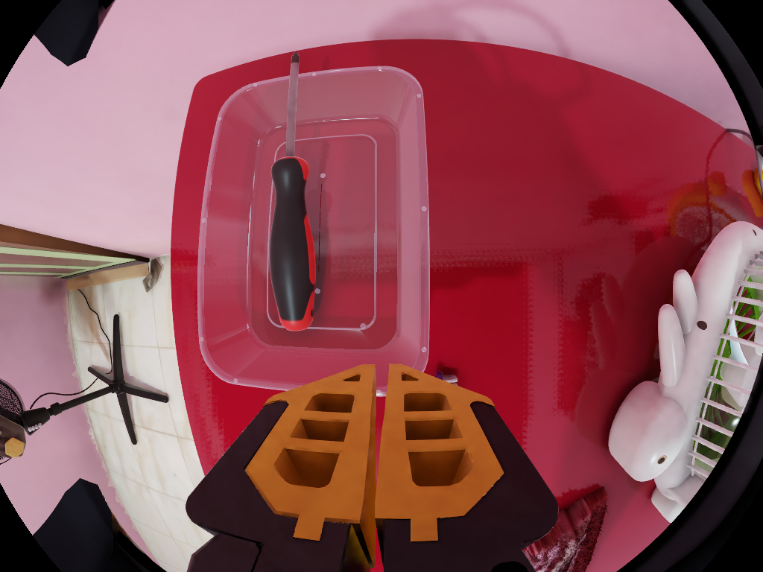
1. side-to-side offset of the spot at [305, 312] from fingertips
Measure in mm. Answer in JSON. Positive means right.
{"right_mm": -42}
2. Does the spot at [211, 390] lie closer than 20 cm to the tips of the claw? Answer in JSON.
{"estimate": true}
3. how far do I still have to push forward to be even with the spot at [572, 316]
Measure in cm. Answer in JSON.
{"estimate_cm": 6.6}
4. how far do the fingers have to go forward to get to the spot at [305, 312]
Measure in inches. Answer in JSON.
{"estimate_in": 2.2}
